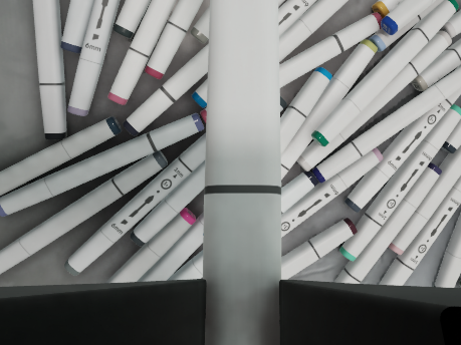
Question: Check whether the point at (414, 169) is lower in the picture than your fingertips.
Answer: No.

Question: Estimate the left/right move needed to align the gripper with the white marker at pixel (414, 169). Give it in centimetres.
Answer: Just about 13.0 cm right.

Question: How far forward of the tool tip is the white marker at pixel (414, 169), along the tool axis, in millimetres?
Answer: About 261 mm.

